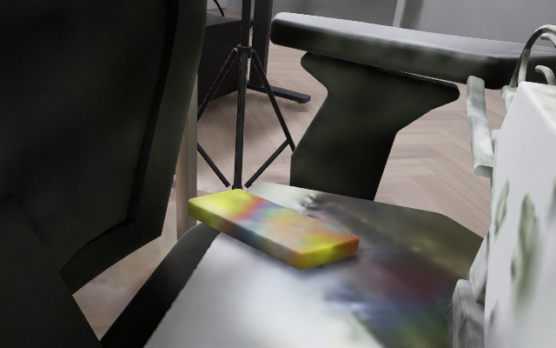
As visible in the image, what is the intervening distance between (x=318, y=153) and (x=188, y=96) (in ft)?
0.458

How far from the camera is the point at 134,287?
1056mm

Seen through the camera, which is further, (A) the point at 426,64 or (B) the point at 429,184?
(B) the point at 429,184

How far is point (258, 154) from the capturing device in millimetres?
1776

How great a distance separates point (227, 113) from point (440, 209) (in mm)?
1078

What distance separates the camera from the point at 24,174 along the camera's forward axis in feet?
0.945

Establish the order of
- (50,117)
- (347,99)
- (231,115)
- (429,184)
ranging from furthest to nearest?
(231,115) → (429,184) → (347,99) → (50,117)

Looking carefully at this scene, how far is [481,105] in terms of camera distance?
325mm

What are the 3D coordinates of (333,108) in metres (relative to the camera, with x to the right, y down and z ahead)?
(0.053, -0.063, 0.437)

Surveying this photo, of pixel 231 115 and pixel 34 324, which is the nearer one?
pixel 34 324

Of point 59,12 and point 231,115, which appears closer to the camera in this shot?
point 59,12

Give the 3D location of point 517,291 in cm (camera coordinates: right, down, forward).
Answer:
(9.9, 4.9, 19.0)

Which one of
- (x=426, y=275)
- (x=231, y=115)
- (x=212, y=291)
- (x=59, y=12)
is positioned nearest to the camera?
(x=59, y=12)

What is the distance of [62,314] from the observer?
0.984 ft

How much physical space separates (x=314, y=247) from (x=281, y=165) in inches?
53.69

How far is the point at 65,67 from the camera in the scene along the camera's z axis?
11.37 inches

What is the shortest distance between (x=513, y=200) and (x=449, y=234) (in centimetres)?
20.1

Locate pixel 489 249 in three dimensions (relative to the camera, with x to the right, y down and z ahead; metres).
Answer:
(0.110, 0.039, 0.237)

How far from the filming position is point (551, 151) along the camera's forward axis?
18.2 cm

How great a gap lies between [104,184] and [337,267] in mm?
201

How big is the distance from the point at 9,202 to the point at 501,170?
28.6 centimetres

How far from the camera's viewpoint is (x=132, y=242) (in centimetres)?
42.0

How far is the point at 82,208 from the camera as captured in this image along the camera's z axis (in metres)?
0.363
